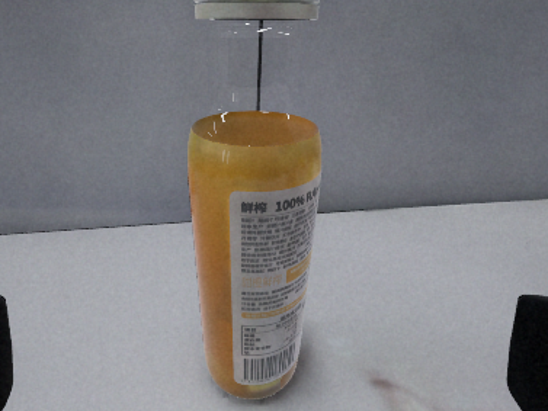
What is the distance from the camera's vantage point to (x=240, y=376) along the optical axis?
15.3cm

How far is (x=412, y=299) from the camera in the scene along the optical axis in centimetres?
23.8

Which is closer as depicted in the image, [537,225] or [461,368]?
[461,368]

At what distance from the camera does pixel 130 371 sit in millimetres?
176

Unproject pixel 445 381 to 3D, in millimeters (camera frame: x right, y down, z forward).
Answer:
(93, 96, 187)

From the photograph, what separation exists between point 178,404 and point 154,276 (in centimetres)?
10.1

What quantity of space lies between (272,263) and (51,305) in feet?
0.603

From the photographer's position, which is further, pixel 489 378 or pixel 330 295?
pixel 330 295

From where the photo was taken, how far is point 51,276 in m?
0.234

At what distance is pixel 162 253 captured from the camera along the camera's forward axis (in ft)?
0.872

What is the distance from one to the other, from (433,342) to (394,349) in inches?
1.05

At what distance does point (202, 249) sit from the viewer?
0.413ft

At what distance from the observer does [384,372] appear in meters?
0.188

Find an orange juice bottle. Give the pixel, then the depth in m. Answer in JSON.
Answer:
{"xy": [269, 225], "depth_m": 0.111}

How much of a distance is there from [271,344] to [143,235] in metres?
0.188

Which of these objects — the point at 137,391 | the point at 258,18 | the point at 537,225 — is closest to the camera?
the point at 258,18

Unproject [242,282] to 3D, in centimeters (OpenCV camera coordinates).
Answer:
(-1.3, 3.0, 12.3)

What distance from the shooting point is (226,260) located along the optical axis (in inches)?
4.73
